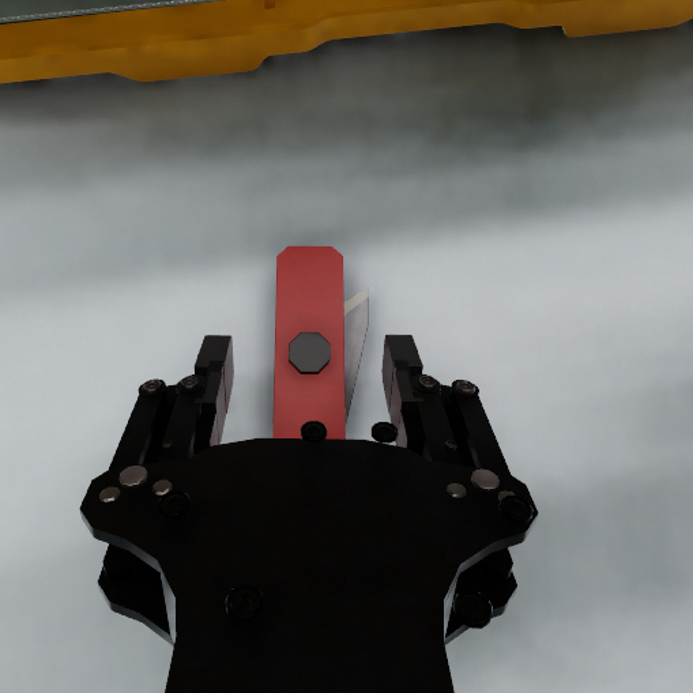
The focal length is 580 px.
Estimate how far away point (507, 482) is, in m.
0.120
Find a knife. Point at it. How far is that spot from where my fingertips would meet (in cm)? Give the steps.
Where the fingertips would meet: at (308, 356), depth ≈ 18.4 cm
Knife: at (316, 376), depth ≈ 19.6 cm
Ahead = object depth - fingertip depth = 19.6 - 18.4 = 1.2 cm
Right of the fingertips ≈ 0.3 cm
Down from the fingertips ≈ 0.8 cm
Straight-line distance = √(ahead² + right² + down²) = √(1.2² + 0.3² + 0.8²) = 1.5 cm
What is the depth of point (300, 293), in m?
0.205
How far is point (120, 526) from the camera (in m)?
0.109
